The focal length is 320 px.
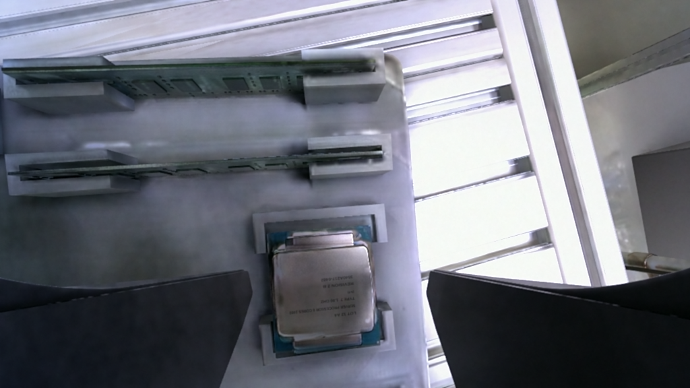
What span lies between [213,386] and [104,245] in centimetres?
9.6

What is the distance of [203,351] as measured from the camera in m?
0.078

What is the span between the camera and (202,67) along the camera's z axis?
0.119 metres

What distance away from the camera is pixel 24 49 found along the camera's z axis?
147 millimetres

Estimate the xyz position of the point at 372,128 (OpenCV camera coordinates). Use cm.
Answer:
(1.3, -3.2, 15.6)

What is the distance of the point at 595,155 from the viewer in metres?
0.174

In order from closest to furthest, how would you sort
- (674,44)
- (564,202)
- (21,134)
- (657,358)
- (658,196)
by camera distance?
1. (657,358)
2. (21,134)
3. (564,202)
4. (674,44)
5. (658,196)

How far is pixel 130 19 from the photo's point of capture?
0.499 ft

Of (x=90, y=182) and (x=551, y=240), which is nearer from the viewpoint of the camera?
(x=90, y=182)

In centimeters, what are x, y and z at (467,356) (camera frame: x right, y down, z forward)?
(3.1, 4.1, 8.0)

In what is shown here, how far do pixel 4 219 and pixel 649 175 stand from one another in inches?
43.76

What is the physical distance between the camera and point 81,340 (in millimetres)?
44

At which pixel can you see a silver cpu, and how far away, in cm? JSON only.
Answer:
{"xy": [303, 287], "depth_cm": 13.4}

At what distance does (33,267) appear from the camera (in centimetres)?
13.9

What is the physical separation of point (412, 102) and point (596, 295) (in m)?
0.138

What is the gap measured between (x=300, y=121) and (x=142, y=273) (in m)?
0.099

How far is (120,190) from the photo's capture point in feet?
0.445

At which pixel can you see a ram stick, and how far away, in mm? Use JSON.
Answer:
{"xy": [191, 168], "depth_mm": 126}

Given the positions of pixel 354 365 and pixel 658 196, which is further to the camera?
pixel 658 196
